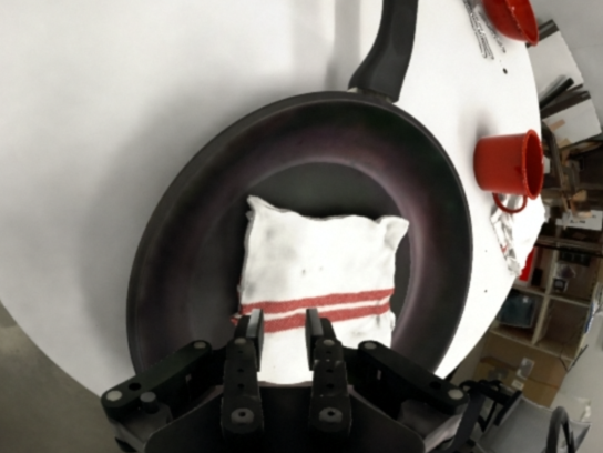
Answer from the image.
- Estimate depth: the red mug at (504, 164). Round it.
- It's roughly 32cm from the lens.
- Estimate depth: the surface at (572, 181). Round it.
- It's roughly 125cm from the lens.
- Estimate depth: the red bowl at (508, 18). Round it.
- It's roughly 33cm from the lens.
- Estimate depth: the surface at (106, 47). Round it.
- It's roughly 16cm from the lens.
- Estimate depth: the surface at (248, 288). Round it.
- It's roughly 21cm from the lens.
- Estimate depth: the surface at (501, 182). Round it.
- It's roughly 33cm from the lens.
